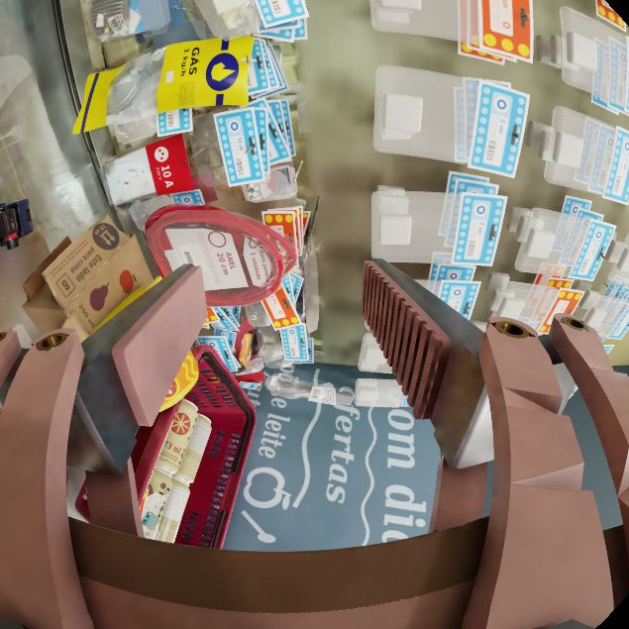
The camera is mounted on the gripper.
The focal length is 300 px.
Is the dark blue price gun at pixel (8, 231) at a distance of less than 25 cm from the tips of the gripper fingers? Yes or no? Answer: No
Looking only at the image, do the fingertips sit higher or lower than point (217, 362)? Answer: Higher
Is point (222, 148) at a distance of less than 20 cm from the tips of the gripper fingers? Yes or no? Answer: No
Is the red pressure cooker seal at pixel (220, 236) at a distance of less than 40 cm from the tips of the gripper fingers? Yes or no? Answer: Yes
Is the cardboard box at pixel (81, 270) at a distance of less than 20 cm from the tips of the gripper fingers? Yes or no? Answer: No
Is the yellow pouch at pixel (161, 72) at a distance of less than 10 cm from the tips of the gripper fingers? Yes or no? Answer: No
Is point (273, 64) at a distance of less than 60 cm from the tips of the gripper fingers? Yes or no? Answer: Yes
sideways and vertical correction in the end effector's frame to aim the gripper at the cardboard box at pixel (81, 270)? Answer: 26.2 cm to the left, 4.6 cm down
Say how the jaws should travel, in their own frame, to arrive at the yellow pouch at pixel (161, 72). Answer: 14.4 cm to the left, 18.8 cm up, 24.4 cm forward
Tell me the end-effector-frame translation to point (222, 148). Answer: 8.1 cm to the left, 8.9 cm up, 29.9 cm forward
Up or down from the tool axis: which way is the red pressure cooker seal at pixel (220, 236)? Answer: Down
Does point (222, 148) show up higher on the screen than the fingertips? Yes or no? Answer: Yes
